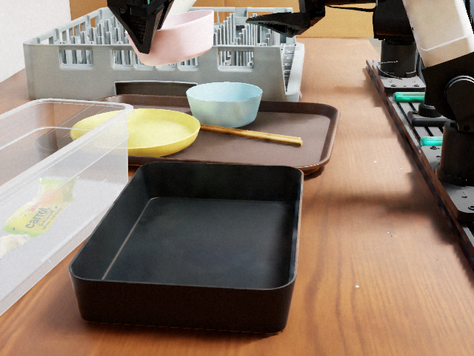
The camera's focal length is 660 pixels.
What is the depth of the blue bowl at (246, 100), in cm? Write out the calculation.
Real size ≈ 10.7 cm
Edges: (189, 105), (259, 105)
Size in the image = 259 − 189 = 70 px
Distance from the camera = focal length × real size ÷ size in the image = 660 × 10.7 ÷ 70 = 100.9 cm
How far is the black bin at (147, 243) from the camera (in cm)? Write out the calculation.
Real size ≈ 19.7 cm
Edges: (88, 237), (298, 250)
Size in the image = √((298 − 88)² + (250 − 237)²) = 210 px
Distance from the camera = focal length × real size ÷ size in the image = 660 × 19.7 ÷ 210 = 61.9 cm
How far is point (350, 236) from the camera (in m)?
0.680
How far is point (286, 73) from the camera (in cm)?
129.3
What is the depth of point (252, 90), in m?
1.061
